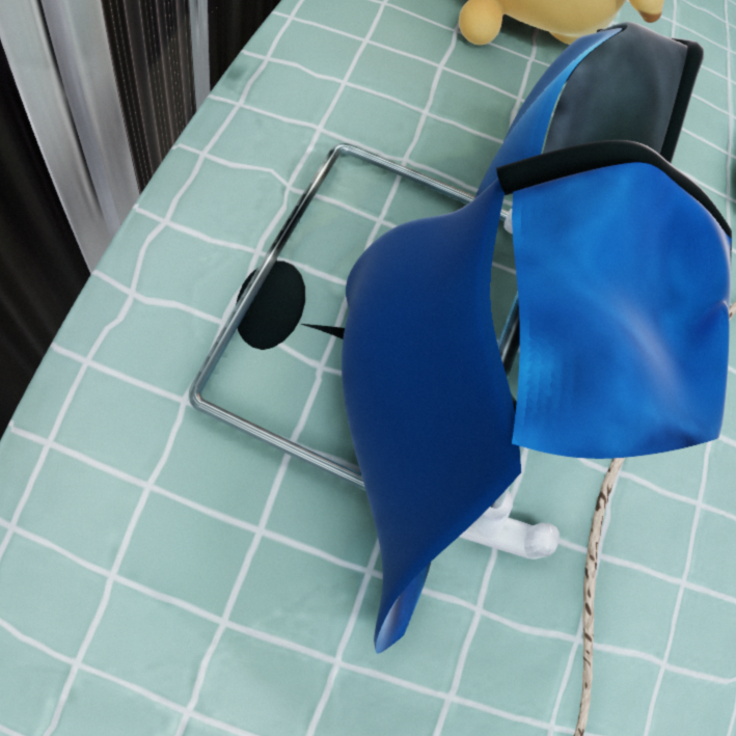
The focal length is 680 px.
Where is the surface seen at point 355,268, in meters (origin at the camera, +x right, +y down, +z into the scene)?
(-0.005, -0.039, 0.268)

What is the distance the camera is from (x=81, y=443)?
10.10 inches

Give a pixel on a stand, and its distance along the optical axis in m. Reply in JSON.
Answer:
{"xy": [261, 274], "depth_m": 0.286}

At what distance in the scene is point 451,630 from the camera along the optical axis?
0.830 ft

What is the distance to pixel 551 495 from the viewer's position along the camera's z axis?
0.916ft

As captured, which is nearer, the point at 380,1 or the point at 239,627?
the point at 239,627

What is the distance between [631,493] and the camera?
0.285 metres

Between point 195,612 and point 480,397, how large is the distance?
15.1 centimetres

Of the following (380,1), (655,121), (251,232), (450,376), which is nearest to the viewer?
(450,376)

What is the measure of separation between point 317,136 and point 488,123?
0.306ft

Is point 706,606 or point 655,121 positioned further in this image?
point 706,606

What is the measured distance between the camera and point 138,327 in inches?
10.91

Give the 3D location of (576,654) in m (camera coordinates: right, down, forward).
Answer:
(0.086, 0.118, 0.256)

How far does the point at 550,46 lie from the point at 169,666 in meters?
0.389

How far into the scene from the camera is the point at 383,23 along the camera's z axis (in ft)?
1.186

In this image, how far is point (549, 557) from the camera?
26.9cm

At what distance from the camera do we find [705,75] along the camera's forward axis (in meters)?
0.398

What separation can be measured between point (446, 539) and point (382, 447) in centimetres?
4.8
